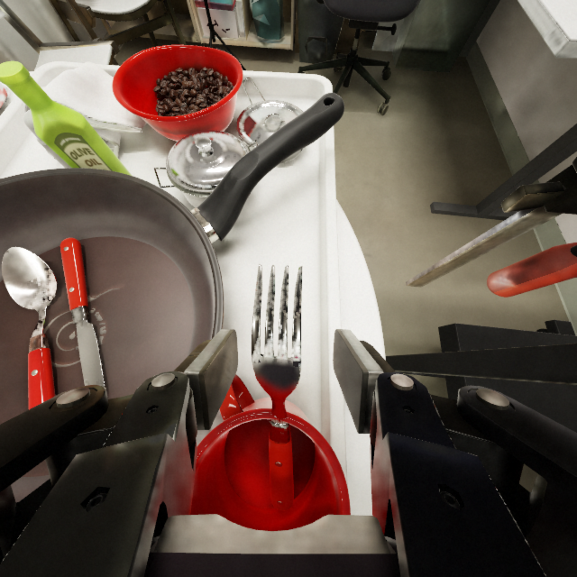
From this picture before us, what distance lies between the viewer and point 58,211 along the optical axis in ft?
0.742

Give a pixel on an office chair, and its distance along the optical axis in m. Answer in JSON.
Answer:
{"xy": [387, 10], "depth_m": 1.015}

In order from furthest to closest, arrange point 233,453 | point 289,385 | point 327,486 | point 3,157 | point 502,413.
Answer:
point 3,157
point 233,453
point 327,486
point 289,385
point 502,413

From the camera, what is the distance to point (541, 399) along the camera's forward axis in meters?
0.665

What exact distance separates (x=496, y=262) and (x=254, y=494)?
1478mm

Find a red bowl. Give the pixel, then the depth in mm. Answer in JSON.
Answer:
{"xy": [136, 100], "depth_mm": 279}

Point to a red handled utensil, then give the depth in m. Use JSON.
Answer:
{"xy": [31, 289], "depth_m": 0.212}

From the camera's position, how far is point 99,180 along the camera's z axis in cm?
20.8

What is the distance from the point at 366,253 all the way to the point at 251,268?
0.976m

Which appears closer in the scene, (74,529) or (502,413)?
(74,529)

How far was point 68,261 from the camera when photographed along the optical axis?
21.6 centimetres

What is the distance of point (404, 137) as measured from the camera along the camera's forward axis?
1.396m

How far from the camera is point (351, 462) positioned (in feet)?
0.591

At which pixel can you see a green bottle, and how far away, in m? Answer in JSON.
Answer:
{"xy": [73, 137], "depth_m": 0.198}

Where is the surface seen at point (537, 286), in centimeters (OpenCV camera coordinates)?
(23.1, -0.2, 19.1)

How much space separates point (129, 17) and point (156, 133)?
155.3 cm

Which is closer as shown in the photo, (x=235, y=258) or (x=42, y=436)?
(x=42, y=436)

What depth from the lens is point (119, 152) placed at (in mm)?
291

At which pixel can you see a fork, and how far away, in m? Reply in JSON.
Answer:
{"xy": [288, 372], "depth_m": 0.099}

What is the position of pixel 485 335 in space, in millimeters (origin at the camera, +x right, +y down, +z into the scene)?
(699, 168, 731)

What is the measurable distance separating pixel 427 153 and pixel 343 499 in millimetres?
1817

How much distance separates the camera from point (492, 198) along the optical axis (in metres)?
1.072

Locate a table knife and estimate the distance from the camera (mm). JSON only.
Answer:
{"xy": [78, 295], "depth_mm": 205}
